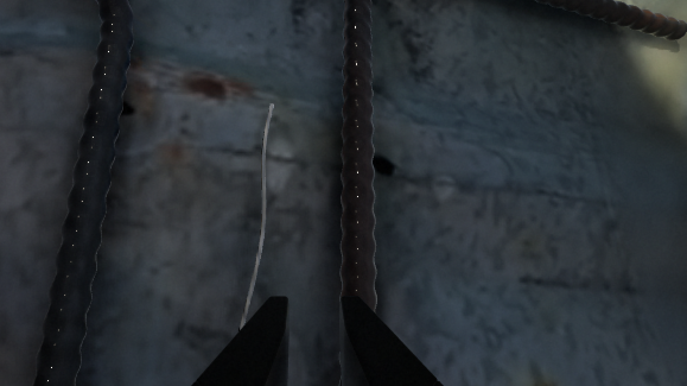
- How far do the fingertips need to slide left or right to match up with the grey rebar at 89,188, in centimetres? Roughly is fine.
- 7 cm left or so.
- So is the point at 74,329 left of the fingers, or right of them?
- Left for the point at 74,329.
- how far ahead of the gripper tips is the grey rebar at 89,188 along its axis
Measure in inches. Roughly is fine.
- 2 in ahead.
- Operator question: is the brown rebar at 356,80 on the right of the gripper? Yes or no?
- Yes
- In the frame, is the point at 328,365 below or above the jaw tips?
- The point at 328,365 appears below the jaw tips in the frame.
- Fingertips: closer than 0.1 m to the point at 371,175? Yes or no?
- Yes
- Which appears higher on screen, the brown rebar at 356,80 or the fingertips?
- In the image, the brown rebar at 356,80 appears higher than the fingertips.
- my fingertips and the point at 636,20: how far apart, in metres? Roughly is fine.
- It measures 0.26 m.
